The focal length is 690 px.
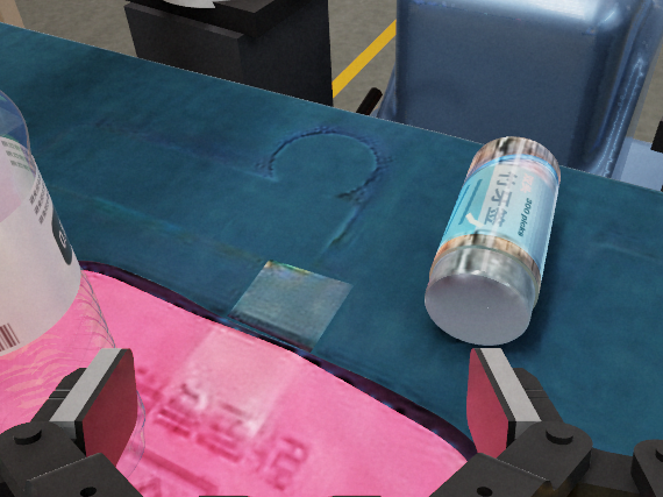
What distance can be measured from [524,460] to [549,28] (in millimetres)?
520

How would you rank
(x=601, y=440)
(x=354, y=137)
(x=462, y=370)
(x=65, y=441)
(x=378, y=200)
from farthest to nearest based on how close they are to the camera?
(x=354, y=137) → (x=378, y=200) → (x=462, y=370) → (x=601, y=440) → (x=65, y=441)

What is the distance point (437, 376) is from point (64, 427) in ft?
0.737

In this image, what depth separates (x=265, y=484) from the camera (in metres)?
0.295

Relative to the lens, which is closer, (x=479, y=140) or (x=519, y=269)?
(x=519, y=269)

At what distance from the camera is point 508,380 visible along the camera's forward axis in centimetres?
15.5

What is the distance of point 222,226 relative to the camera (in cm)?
42.1

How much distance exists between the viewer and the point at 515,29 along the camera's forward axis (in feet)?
1.925

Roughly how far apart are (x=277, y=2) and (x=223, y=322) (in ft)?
1.153

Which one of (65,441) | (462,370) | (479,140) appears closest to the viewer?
(65,441)

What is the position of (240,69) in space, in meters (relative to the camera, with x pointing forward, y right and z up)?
(0.621, -0.082, 0.161)

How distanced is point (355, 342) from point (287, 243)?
84 mm

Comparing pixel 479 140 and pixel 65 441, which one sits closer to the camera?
pixel 65 441

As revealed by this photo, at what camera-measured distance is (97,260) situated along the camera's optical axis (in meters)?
0.405

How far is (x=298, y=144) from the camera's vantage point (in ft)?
1.571

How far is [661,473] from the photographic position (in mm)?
120

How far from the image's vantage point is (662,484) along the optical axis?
0.384ft

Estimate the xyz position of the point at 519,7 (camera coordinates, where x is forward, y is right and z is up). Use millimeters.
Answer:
(578, 156, 200)

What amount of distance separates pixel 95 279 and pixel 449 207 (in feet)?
0.698

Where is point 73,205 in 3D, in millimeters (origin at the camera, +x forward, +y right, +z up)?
(443, -166, 28)

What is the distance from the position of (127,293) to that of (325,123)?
0.641ft

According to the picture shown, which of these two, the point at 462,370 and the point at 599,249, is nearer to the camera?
the point at 462,370

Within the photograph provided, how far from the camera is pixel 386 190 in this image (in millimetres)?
439
